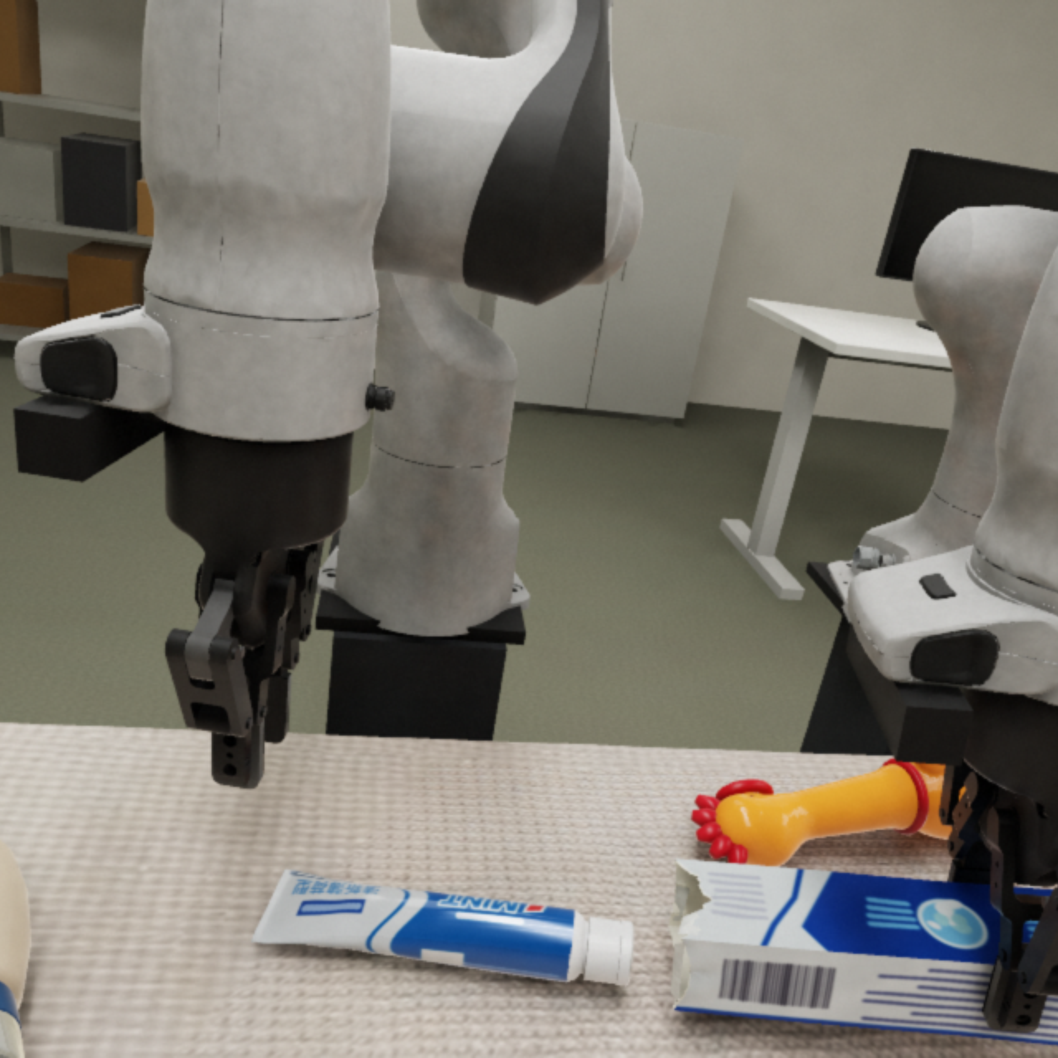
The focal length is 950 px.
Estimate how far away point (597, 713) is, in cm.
201.2
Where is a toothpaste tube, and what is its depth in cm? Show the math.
Pixel: (309, 910)
Opposite edges: (268, 905), (586, 946)
Size in pixels = sqrt((586 - 268)^2 + (946 - 905)^2) = 321 px
Real size ≈ 16.3 cm
Distance from the camera = focal length * real size / size in pixels = 950 * 16.3 / 321 = 48.2 cm
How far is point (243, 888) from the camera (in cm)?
50.3
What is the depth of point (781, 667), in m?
2.321
